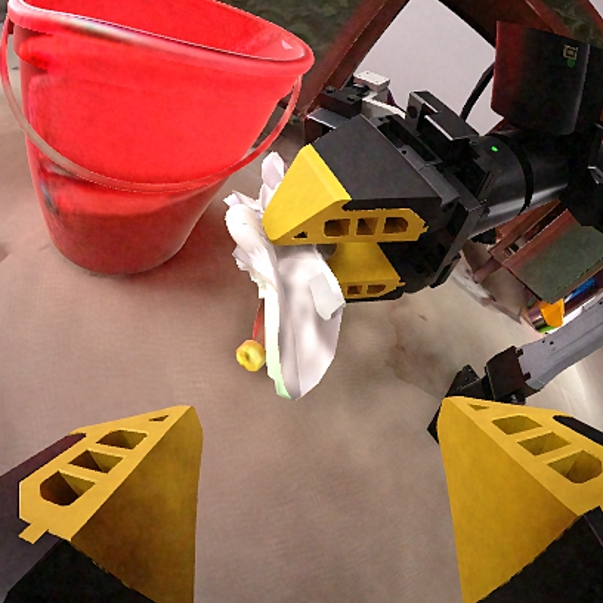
The direct distance between the crumpled paper at x=294, y=314 and the red plastic bucket at x=151, y=105 works out to 17.8 centimeters.
The Euclidean distance from the surface at x=101, y=82 to the surface at x=515, y=144 measures 25.7 centimeters.
For the crumpled paper at x=294, y=314 versus the red plastic bucket at x=151, y=105, closer to the camera is the crumpled paper.
A string stretched from the surface at x=476, y=145 to the surface at x=254, y=263 would measure 10.8 centimeters.
Between the surface at x=476, y=145 and the surface at x=101, y=82, the one more in the foreground is the surface at x=476, y=145.
